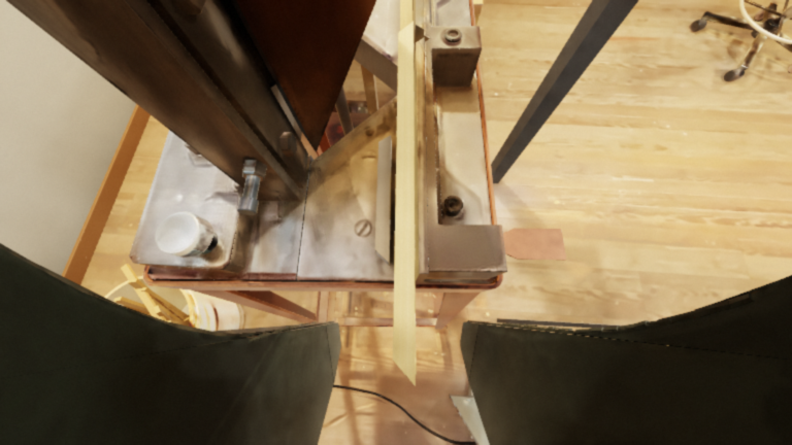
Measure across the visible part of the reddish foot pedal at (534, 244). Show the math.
Real size ≈ 8.4 cm
Opposite edges: (534, 259), (535, 228)
Size in the image = √((535 − 534)² + (259 − 228)²) = 31 px
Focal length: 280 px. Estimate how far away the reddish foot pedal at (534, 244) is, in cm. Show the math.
Distance from the camera = focal length × real size ÷ size in the image = 280 × 8.4 ÷ 31 = 75.9 cm
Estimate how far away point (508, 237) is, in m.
0.736
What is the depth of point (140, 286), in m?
0.802
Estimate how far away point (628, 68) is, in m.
1.434
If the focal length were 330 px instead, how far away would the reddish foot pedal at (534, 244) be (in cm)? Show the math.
Distance from the camera = focal length × real size ÷ size in the image = 330 × 8.4 ÷ 31 = 89.4 cm
